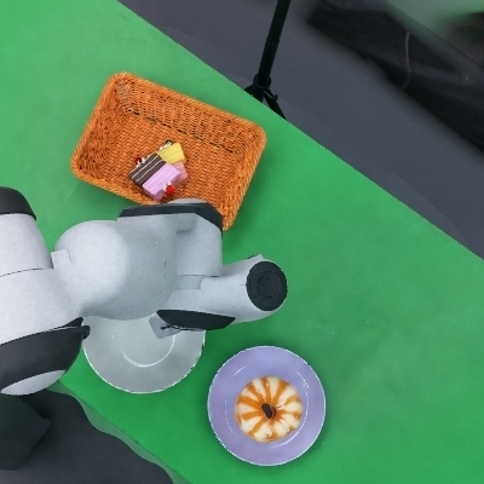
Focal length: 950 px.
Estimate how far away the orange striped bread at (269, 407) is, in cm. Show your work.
True size ~ 11.2 cm
Endpoints: (234, 413), (302, 403)
Apparent size = sqrt((302 - 234)**2 + (413 - 403)**2) = 69 px
Depth = focal length * true size / apparent size = 950 * 11.2 / 69 = 154.2 cm
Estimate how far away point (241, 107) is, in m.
1.773
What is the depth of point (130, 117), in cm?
174.5
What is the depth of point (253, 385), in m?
1.559
